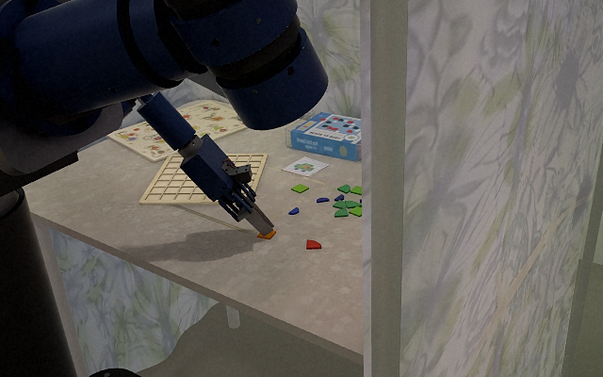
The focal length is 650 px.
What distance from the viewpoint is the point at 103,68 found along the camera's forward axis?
0.515 m

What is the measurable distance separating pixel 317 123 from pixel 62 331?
764 mm

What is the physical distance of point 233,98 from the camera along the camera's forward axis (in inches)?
20.60

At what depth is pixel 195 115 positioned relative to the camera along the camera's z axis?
1663 mm

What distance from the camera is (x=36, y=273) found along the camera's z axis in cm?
82.8

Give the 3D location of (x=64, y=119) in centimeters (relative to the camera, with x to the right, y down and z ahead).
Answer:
(-21.5, -6.3, 58.5)

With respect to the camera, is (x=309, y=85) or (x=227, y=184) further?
(x=227, y=184)

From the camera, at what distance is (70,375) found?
3.019 ft

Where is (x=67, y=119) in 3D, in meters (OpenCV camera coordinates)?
(-0.213, -0.063, 0.588)

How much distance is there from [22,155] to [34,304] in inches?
13.41

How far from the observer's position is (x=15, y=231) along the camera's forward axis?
2.571 feet

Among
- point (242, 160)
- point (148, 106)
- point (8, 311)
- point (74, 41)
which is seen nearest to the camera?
point (74, 41)

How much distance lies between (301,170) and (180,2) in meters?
0.901

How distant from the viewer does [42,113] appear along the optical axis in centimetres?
56.7

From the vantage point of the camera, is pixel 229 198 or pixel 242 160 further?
pixel 242 160

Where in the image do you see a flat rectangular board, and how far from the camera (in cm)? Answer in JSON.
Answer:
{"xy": [237, 126], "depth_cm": 157.8}

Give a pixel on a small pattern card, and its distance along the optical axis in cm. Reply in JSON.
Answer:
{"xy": [311, 169], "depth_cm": 135.4}

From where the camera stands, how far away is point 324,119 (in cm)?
149.9

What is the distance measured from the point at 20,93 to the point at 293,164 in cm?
86.0
